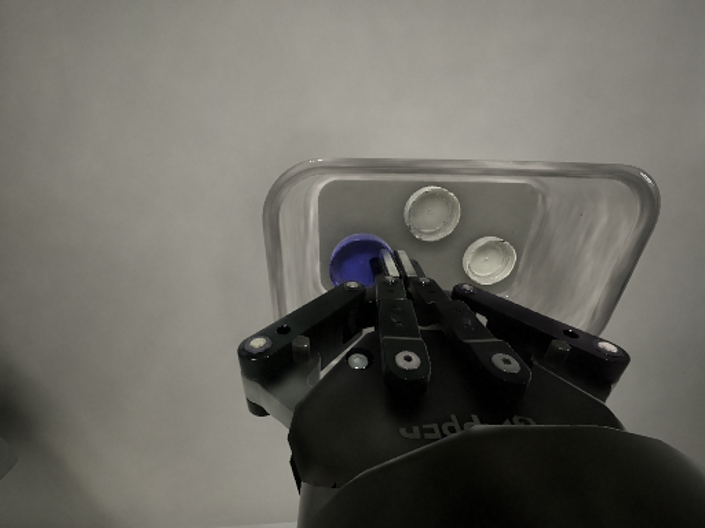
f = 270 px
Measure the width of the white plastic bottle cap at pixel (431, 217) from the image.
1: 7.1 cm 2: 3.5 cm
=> 2
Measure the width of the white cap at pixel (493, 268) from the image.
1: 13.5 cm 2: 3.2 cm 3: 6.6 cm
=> 2
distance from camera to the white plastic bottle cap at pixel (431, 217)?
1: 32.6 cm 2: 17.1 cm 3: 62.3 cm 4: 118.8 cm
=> 2
